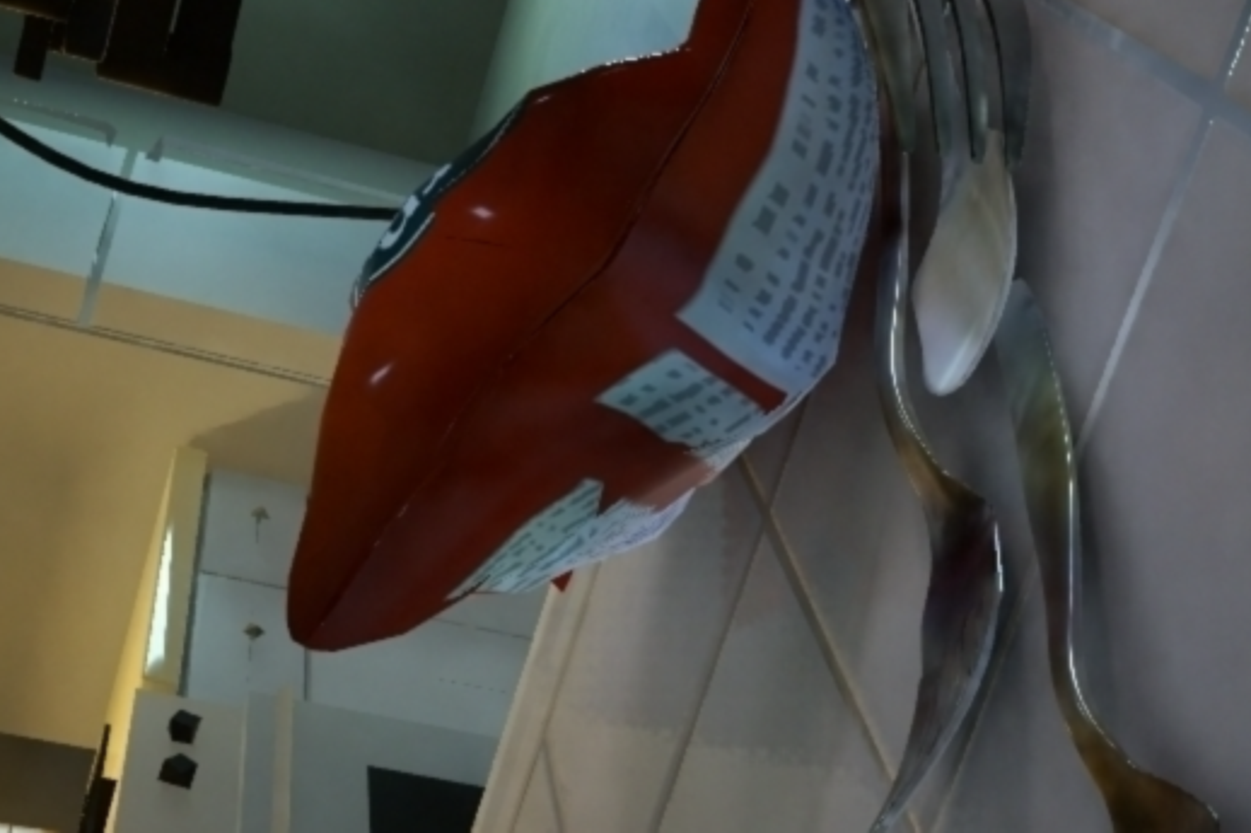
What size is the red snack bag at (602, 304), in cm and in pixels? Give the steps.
Actual span ≈ 12.5 cm
Edges: (287, 579), (874, 69)
Span in the image = √((874 - 287)² + (579 - 69)²) = 778 px
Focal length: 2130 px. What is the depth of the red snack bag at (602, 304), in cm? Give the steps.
Depth = focal length × actual span / span in the image = 2130 × 12.5 / 778 = 34.2 cm
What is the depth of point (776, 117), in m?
0.35
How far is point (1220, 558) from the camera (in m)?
0.24
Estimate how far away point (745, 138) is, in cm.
35.0
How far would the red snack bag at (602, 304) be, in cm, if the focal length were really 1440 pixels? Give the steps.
Depth = focal length × actual span / span in the image = 1440 × 12.5 / 778 = 23.1 cm
